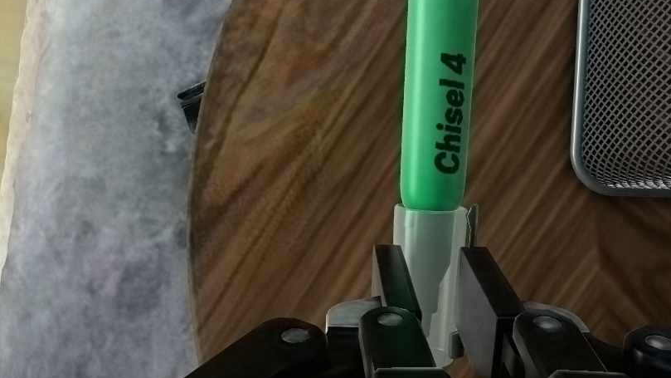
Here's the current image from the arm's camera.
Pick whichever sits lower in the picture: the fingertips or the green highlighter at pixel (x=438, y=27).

the fingertips

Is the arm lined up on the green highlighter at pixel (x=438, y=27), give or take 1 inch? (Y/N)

N

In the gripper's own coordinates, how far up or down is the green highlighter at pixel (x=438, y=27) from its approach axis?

2.5 inches up

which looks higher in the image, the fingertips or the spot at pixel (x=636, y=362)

the fingertips

